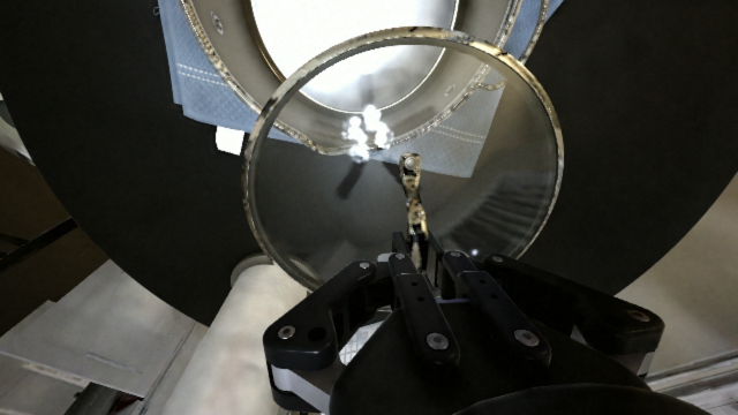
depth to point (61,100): 30.9 centimetres
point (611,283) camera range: 50.7 centimetres
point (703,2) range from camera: 27.6 centimetres
